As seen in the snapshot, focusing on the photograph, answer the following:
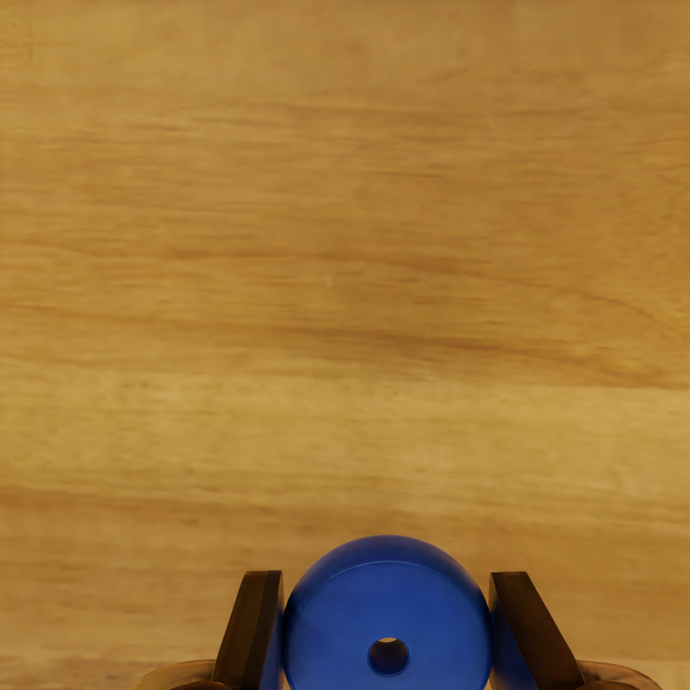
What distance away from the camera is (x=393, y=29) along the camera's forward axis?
187 millimetres

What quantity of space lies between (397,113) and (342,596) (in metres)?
0.12

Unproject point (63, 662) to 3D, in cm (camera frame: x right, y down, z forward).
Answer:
(-7.9, 8.9, 21.0)

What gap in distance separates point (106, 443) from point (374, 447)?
0.236 feet

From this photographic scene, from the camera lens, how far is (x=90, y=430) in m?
0.20

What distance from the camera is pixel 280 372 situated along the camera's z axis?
19.9cm

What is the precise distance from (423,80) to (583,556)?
0.438 feet

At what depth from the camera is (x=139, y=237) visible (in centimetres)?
19.4

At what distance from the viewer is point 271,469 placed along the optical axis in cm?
20.2

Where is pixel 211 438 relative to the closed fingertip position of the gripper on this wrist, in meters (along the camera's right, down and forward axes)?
(-0.044, -0.027, 0.058)

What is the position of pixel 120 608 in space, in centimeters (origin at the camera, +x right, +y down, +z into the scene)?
(-6.2, 7.3, 20.8)

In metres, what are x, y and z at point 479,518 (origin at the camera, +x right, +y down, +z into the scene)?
(0.036, 0.047, 0.204)

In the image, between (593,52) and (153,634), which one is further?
(153,634)

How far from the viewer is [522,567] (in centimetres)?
20.5

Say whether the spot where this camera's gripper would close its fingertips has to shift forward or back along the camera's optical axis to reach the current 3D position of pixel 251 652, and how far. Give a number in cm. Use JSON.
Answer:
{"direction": "back", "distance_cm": 3.1}

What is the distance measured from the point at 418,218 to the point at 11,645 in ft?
0.53

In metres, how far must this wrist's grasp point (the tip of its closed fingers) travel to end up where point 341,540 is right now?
0.06

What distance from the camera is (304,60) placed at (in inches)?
7.40

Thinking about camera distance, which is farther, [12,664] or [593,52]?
[12,664]

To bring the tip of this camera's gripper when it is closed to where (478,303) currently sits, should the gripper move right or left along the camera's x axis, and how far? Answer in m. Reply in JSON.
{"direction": "right", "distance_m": 0.027}

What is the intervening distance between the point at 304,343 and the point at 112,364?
0.168 feet

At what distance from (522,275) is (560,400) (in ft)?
0.12

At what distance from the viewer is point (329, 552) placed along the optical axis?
136mm

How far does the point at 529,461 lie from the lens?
20.1cm
